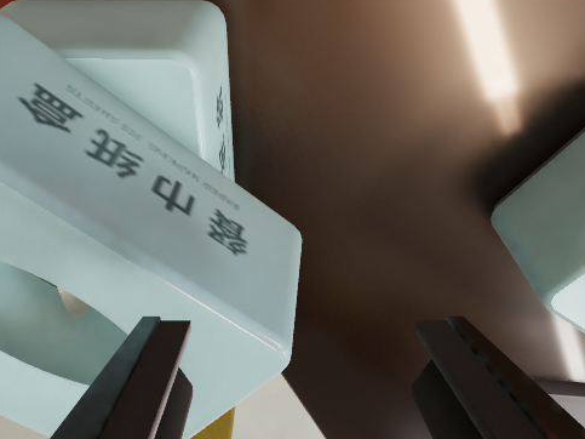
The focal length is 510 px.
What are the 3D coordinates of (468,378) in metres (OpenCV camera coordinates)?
(0.033, 0.030, 0.100)

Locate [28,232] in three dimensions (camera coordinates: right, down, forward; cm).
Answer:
(-7.7, 0.4, 14.5)

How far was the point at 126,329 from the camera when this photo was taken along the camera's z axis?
0.17 meters

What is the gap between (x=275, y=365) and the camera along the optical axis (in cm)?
17.7

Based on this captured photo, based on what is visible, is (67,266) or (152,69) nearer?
(67,266)

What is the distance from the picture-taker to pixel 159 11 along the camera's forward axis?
0.22 meters

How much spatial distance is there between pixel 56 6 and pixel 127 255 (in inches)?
5.84

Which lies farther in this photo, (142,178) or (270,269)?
(270,269)

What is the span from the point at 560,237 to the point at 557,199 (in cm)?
2.3

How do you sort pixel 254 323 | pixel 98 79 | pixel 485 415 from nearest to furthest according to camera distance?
pixel 485 415 → pixel 254 323 → pixel 98 79

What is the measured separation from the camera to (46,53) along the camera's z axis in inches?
7.03

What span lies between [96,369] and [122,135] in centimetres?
12.2

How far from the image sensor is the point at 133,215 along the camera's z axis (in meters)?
0.16

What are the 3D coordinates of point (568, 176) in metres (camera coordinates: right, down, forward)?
(0.144, -0.023, 0.272)

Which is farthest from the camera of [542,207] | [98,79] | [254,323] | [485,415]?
[542,207]

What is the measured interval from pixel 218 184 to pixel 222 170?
0.05m

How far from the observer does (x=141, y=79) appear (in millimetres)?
190

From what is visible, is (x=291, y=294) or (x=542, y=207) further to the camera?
(x=542, y=207)

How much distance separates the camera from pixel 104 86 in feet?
0.63

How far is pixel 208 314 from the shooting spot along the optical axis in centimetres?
16.3

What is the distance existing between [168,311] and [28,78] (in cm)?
9.1

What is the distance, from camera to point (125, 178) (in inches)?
6.59

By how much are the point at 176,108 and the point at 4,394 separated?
12.7 cm
